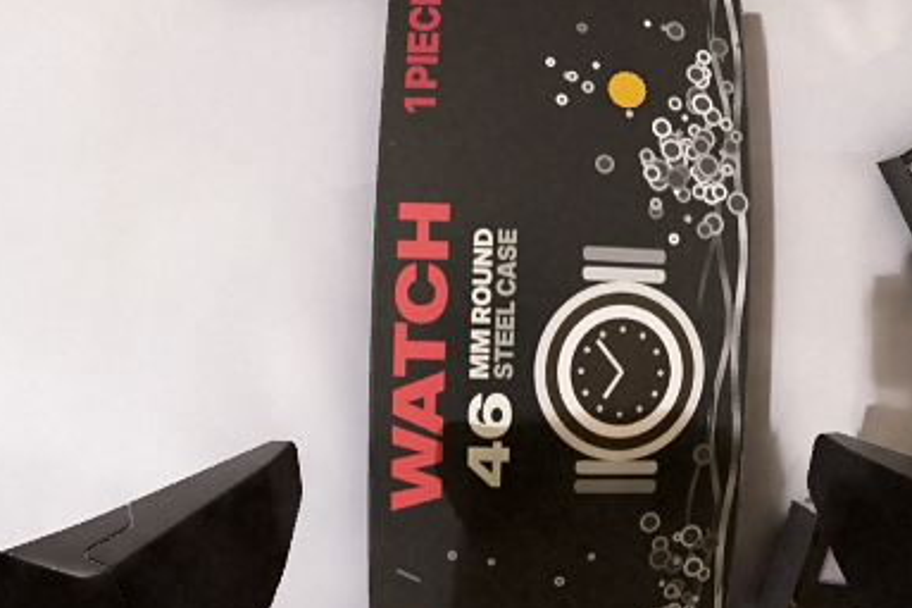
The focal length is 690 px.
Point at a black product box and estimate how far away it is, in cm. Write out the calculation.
Position in the image: (503, 473)
Edges: (369, 340), (749, 352)
Apparent size = sqrt((749 - 369)**2 + (352 - 340)**2) = 380 px
Physical size ~ 8.2 cm
Depth = focal length * physical size / apparent size = 690 * 8.2 / 380 = 14.9 cm
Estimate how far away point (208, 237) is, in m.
0.160
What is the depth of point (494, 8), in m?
0.141
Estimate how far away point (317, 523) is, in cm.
15.9
